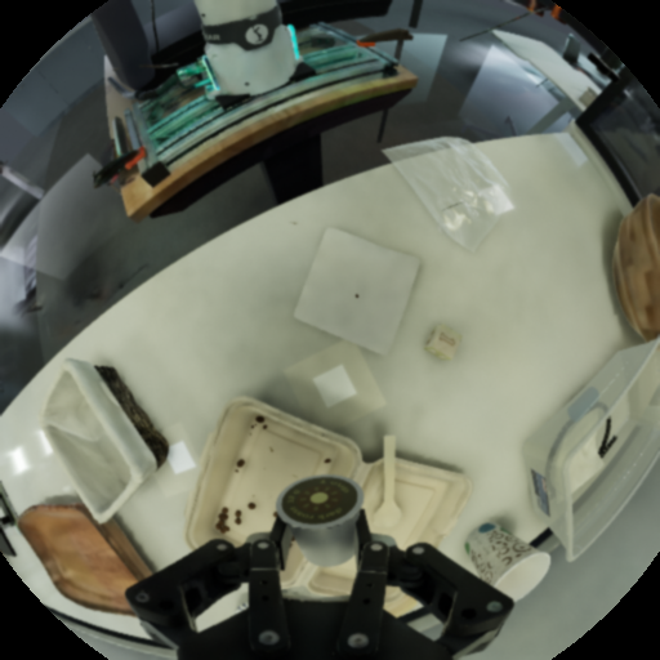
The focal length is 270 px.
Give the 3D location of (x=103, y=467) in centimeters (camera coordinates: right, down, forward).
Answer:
(-33.2, 20.1, 26.8)

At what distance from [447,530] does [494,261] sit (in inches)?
14.22

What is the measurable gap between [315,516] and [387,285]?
10.26 inches

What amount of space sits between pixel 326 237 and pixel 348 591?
1.548 feet

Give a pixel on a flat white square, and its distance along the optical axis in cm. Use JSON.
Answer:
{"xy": [344, 304], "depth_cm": 31.6}

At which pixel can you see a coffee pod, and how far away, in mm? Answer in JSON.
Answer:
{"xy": [315, 498], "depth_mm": 133}

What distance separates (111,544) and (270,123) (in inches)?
27.67

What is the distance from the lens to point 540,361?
0.308 meters

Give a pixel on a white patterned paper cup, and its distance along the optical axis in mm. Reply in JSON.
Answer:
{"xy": [526, 562], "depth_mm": 199}

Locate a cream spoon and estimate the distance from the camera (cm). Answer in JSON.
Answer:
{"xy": [387, 516], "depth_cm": 27.9}

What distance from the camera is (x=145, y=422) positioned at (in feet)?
0.930

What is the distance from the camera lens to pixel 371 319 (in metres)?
0.314

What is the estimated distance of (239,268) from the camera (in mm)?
324

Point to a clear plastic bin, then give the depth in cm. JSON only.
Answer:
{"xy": [549, 478], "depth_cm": 22.4}

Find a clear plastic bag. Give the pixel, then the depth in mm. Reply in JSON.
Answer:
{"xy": [473, 188], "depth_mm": 299}

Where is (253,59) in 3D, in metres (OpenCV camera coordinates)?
(-0.112, -0.393, 0.247)

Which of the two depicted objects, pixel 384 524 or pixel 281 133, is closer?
pixel 384 524

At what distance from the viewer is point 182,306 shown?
319 mm

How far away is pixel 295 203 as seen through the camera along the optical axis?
13.14 inches

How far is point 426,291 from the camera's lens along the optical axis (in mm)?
319

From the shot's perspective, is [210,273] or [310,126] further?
[310,126]

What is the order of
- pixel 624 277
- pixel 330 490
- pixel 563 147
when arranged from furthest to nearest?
pixel 563 147 → pixel 624 277 → pixel 330 490

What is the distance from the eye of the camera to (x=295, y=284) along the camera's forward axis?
1.052ft
